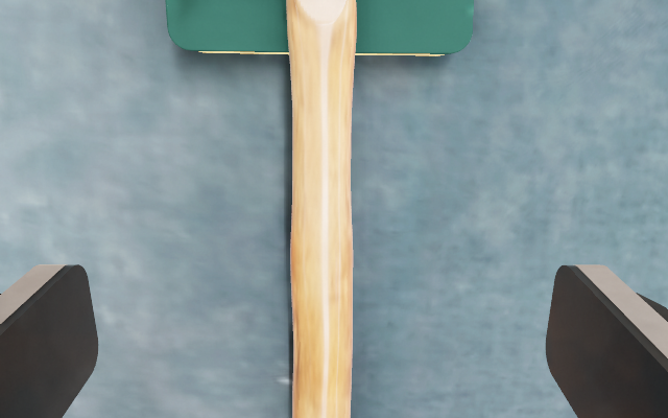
- What's the distance to point (539, 270) from the camera position?
- About 10 inches
- Which is further into the scene, point (477, 318) or point (565, 322)?
- Point (477, 318)
- In this picture, how far from the camera is point (579, 187)?
- About 9 inches
- Quick check: how far is point (477, 318) from point (52, 234)?
- About 8 inches
- In terms of distance from the camera, by what margin does point (52, 234) exceed point (295, 77)?
- About 2 inches
- camera to point (52, 281) distance pls
- About 3 inches
